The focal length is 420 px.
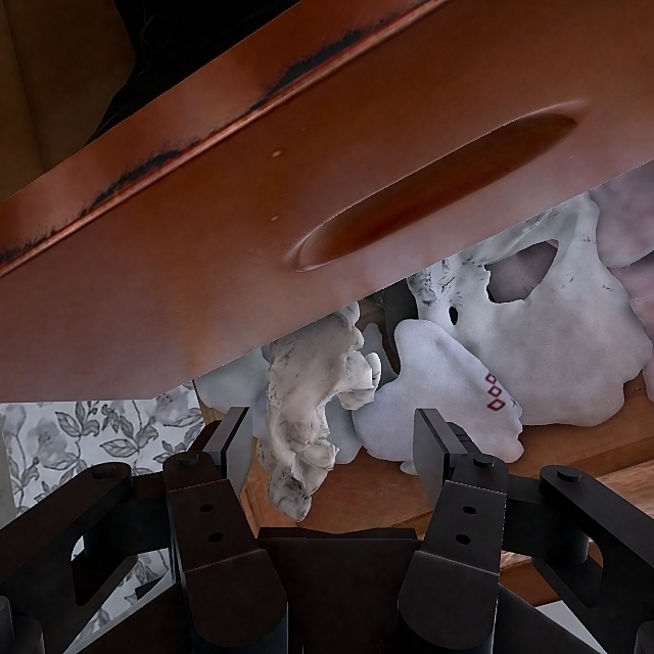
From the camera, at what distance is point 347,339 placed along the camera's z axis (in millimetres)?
232

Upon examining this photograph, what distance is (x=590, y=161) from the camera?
16.9 centimetres

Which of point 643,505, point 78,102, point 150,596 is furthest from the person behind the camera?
point 150,596

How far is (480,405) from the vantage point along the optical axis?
0.856ft

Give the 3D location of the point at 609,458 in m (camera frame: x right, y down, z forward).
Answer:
(0.177, 0.082, 0.265)

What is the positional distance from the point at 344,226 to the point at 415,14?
0.08m

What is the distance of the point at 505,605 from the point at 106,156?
0.12 m

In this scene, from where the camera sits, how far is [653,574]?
0.07 metres

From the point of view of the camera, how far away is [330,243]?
15.9cm

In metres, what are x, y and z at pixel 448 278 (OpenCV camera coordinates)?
(0.077, -0.031, 0.270)

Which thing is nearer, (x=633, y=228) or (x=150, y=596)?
(x=633, y=228)

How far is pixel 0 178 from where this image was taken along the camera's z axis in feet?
0.67

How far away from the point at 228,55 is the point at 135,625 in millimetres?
103

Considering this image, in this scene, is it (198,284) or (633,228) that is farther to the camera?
(633,228)

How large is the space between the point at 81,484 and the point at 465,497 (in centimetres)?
8.4

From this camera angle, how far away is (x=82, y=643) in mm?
356

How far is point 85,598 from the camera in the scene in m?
0.09
